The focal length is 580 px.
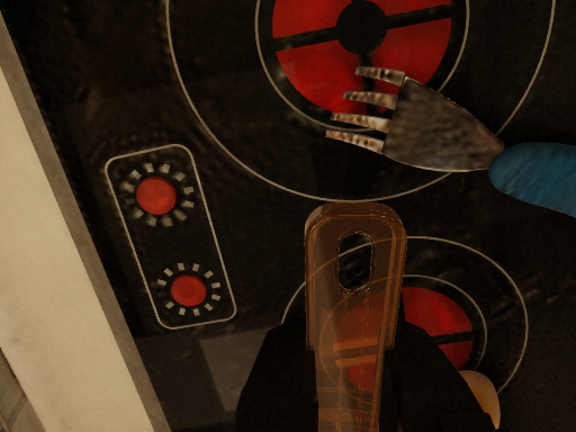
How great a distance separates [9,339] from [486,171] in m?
0.181

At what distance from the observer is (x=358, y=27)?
0.528ft

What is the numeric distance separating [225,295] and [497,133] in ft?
0.342

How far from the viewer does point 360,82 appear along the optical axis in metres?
0.168

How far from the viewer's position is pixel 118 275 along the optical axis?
0.198 meters

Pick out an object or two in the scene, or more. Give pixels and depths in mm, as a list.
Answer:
- blue handled fork [417, 128]: 171 mm
- translucent amber pot [370, 320]: 132 mm

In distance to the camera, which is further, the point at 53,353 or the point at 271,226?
the point at 53,353

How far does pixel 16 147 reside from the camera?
7.15 inches

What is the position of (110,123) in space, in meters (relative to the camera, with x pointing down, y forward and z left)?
(-0.028, 0.174, 0.053)

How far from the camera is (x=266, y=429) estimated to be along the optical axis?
4.36 inches

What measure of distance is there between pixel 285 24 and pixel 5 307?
0.143m

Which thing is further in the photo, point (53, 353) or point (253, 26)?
point (53, 353)

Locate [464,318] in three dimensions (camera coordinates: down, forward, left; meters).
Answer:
(0.037, 0.206, -0.063)

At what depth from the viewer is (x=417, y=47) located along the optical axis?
163mm

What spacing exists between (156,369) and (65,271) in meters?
0.050

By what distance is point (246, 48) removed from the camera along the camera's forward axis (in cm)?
16.4

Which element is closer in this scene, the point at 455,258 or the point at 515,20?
the point at 515,20

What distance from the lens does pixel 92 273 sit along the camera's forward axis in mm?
198
